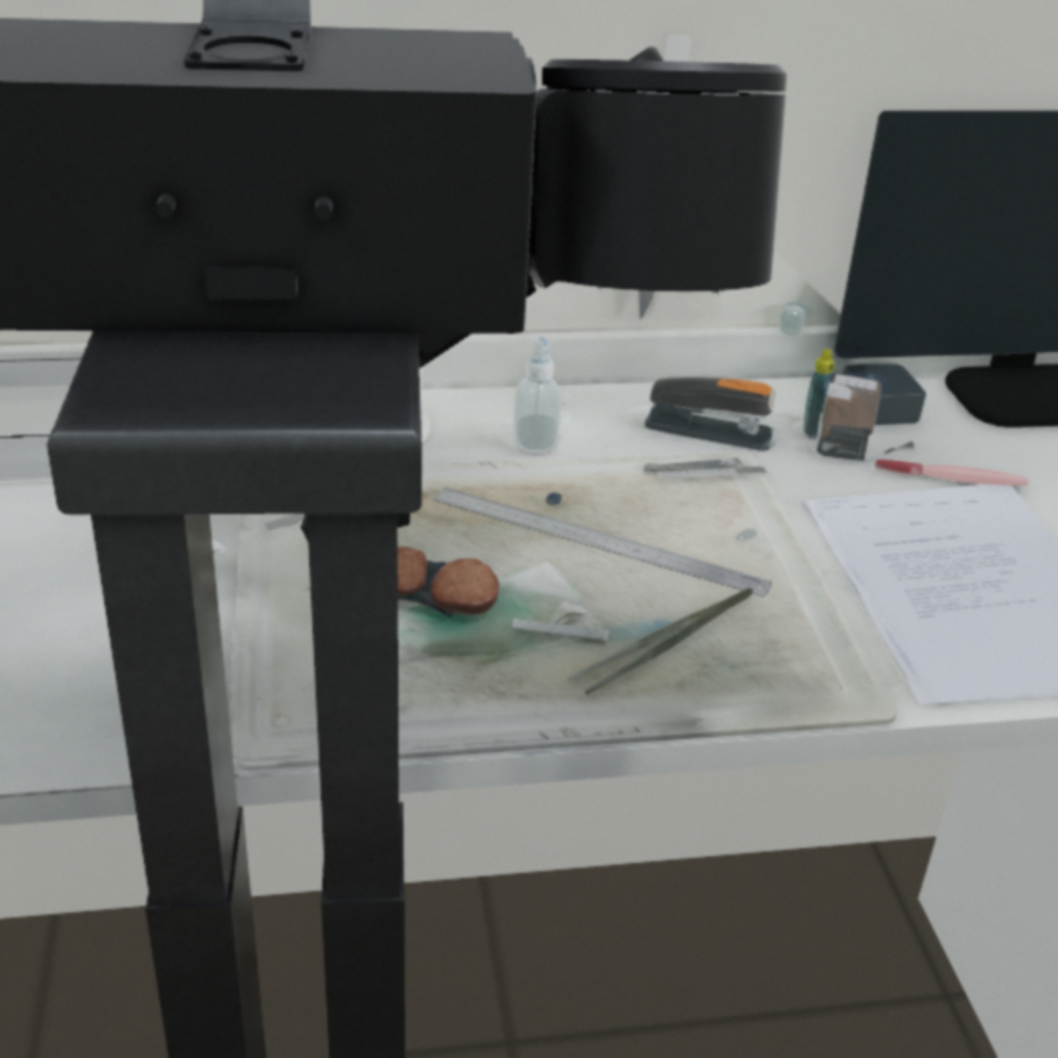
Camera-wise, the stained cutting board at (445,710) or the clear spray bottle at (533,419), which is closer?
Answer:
the stained cutting board
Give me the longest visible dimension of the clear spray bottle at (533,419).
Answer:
~7.4 centimeters
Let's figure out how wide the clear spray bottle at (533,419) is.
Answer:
~4.5 centimeters
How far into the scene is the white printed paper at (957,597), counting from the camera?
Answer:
~119.9 centimeters
